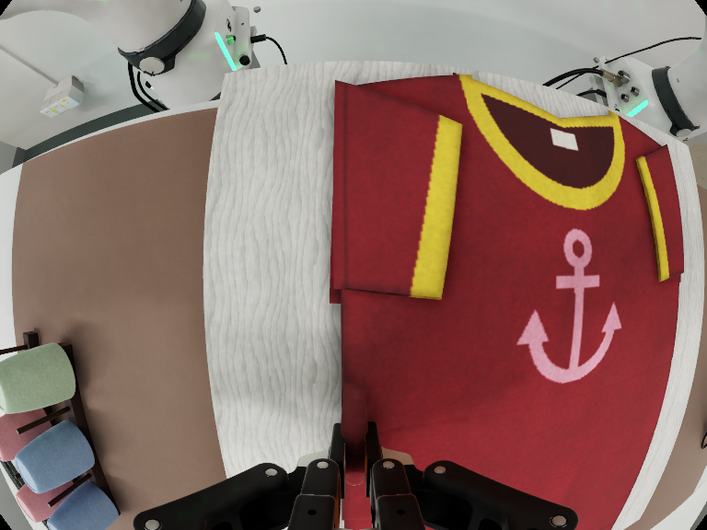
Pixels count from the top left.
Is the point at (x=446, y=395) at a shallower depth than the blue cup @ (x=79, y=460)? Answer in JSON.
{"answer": true}

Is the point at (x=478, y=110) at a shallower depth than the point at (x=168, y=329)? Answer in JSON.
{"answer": true}

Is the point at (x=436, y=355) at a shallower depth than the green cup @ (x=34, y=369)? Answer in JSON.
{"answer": true}

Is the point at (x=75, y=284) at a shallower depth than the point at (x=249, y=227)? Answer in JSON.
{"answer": false}

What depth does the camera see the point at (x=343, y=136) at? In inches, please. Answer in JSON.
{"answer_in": 5.8}

